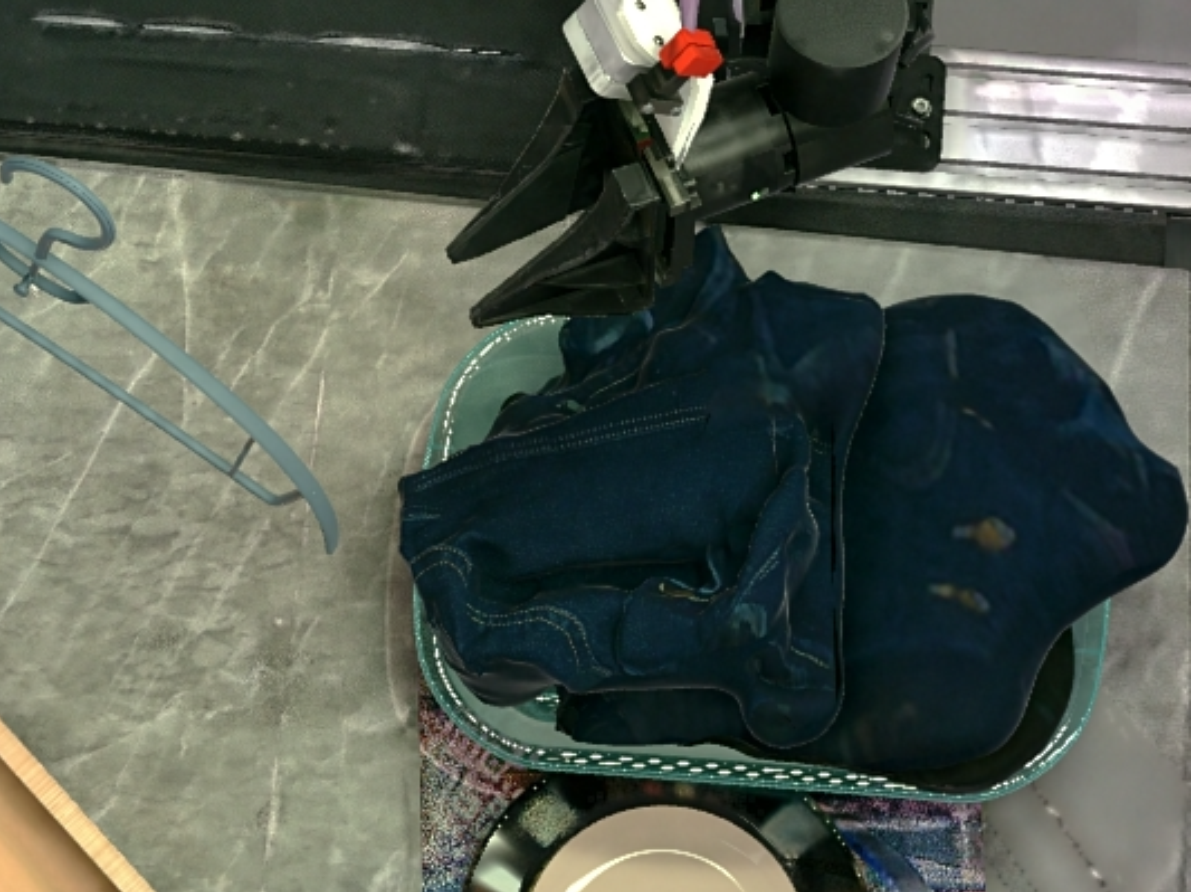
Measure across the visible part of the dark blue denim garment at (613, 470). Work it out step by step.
Physical span: about 20.7 cm
Edges: (456, 453), (842, 497)
Span in pixels = sqrt((842 - 456)^2 + (497 - 453)^2) = 388 px
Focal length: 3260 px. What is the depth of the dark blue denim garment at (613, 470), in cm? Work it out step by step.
Distance from the camera = focal length * physical span / span in pixels = 3260 * 20.7 / 388 = 173.9 cm
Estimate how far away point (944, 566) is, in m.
1.720
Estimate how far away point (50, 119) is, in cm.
192.2
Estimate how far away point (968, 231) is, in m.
1.918
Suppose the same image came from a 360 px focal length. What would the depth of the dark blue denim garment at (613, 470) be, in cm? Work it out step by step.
Distance from the camera = focal length * physical span / span in pixels = 360 * 20.7 / 388 = 19.2 cm
